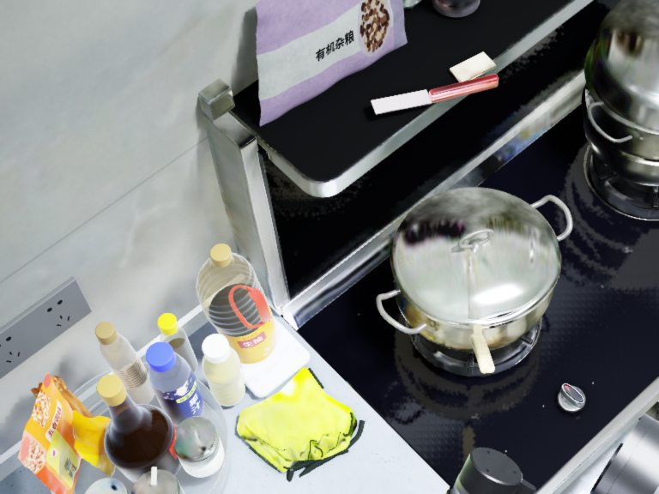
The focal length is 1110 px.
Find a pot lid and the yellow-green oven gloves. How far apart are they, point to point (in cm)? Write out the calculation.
Pot lid: at (476, 270), depth: about 163.5 cm
Yellow-green oven gloves: at (309, 436), depth: about 169.7 cm
Difference in the image plane: about 35.5 cm
Depth difference = 169.7 - 163.5 = 6.2 cm
Total distance = sqrt(difference in the image plane^2 + depth difference^2) = sqrt(35.5^2 + 6.2^2) = 36.0 cm
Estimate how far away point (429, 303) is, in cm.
163.2
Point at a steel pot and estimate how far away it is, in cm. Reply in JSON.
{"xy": [446, 332], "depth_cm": 166.0}
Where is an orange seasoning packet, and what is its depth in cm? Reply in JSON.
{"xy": [46, 436], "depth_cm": 157.2}
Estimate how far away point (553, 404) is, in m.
1.72
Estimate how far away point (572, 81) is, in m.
2.02
